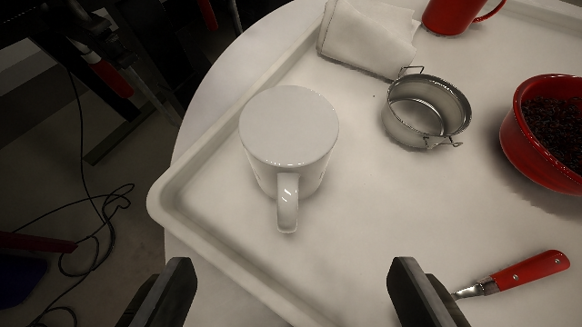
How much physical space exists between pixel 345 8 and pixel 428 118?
19.0cm

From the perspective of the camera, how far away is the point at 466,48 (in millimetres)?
355

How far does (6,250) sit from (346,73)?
1.33m

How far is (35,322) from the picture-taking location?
75.7 cm

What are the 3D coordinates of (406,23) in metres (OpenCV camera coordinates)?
(0.192, -0.235, 0.342)

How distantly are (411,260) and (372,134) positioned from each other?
8.61 inches

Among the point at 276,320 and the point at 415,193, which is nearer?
the point at 276,320

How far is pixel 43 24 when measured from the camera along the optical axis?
0.769 ft

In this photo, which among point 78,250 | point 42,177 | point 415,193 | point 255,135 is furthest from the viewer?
point 42,177

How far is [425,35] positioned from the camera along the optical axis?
0.37 meters

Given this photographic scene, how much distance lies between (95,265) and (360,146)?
115.7 cm

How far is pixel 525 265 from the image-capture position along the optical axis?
19.8cm

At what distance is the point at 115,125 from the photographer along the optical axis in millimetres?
1173

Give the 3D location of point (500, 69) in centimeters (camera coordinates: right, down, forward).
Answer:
(34.2, -15.4, 33.4)

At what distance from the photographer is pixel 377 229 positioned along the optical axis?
0.727 feet

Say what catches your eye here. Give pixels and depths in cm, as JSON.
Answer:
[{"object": "red handled utensil", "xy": [543, 264], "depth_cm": 19.8}, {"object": "white mug", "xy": [295, 164], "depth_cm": 14.8}, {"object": "red bowl", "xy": [531, 153], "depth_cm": 21.6}, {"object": "silver pot", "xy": [426, 123], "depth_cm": 28.1}, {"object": "red mug", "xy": [456, 23], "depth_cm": 34.3}, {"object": "white folded cloth", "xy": [343, 28], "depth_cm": 29.2}]

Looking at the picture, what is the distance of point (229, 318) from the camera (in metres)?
0.19

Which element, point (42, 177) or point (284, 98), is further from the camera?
point (42, 177)
